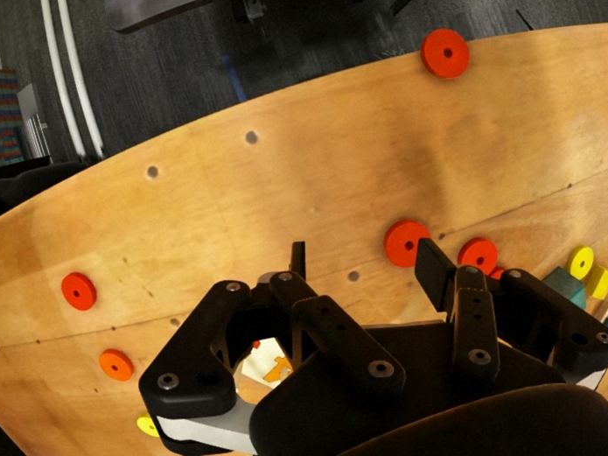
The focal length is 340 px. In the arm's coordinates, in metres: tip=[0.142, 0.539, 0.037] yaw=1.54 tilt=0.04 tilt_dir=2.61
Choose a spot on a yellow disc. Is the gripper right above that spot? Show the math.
Yellow disc: at (577, 258)
Spot straight below the gripper: (341, 211)
Offset right in the image ≈ 0.245 m
Offset up in the image ≈ -0.048 m
Image right, in the arm's axes = (cos(yaw), sin(yaw)) = (cos(1.54), sin(1.54)) = (0.031, 1.000)
Image up, in the arm's axes = (-sin(yaw), cos(yaw)) = (-1.000, 0.031)
Move = offset right × image right + offset up × image up = 0.245 × (0.031, 1.000) + (-0.048) × (-1.000, 0.031) = (0.056, 0.244) m
New position = tip + move = (0.142, 0.539) + (0.056, 0.244) = (0.198, 0.783) m
Distance to move = √(0.056² + 0.244²) = 0.250 m
Lined up (within 0.02 m)? 0.250 ≥ 0.02, so no
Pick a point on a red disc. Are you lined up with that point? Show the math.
Red disc: at (443, 70)
Spot straight below the gripper: (341, 211)
Offset right in the image ≈ 0.071 m
Offset up in the image ≈ 0.105 m
Image right, in the arm's axes = (cos(yaw), sin(yaw)) = (cos(1.54), sin(1.54)) = (0.031, 1.000)
Image up, in the arm's axes = (-sin(yaw), cos(yaw)) = (-1.000, 0.031)
Move = offset right × image right + offset up × image up = 0.071 × (0.031, 1.000) + 0.105 × (-1.000, 0.031) = (-0.103, 0.074) m
New position = tip + move = (0.142, 0.539) + (-0.103, 0.074) = (0.039, 0.613) m
Distance to move = √((-0.103)² + 0.074²) = 0.127 m
Lined up (within 0.02 m)? 0.127 ≥ 0.02, so no
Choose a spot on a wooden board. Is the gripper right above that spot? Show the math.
Wooden board: at (606, 309)
Spot straight below the gripper: (341, 211)
Offset right in the image ≈ 0.334 m
Offset up in the image ≈ -0.122 m
Image right, in the arm's axes = (cos(yaw), sin(yaw)) = (cos(1.54), sin(1.54)) = (0.031, 1.000)
Image up, in the arm's axes = (-sin(yaw), cos(yaw)) = (-1.000, 0.031)
Move = offset right × image right + offset up × image up = 0.334 × (0.031, 1.000) + (-0.122) × (-1.000, 0.031) = (0.132, 0.330) m
New position = tip + move = (0.142, 0.539) + (0.132, 0.330) = (0.274, 0.869) m
Distance to move = √(0.132² + 0.330²) = 0.355 m
Lined up (within 0.02 m)? 0.355 ≥ 0.02, so no
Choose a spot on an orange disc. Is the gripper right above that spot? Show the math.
Orange disc: at (122, 363)
Spot straight below the gripper: (341, 211)
Offset right in the image ≈ -0.203 m
Offset up in the image ≈ -0.151 m
Image right, in the arm's axes = (cos(yaw), sin(yaw)) = (cos(1.54), sin(1.54)) = (0.031, 1.000)
Image up, in the arm's axes = (-sin(yaw), cos(yaw)) = (-1.000, 0.031)
Move = offset right × image right + offset up × image up = -0.203 × (0.031, 1.000) + (-0.151) × (-1.000, 0.031) = (0.145, -0.208) m
New position = tip + move = (0.142, 0.539) + (0.145, -0.208) = (0.287, 0.331) m
Distance to move = √(0.145² + (-0.208)²) = 0.254 m
Lined up (within 0.02 m)? 0.254 ≥ 0.02, so no
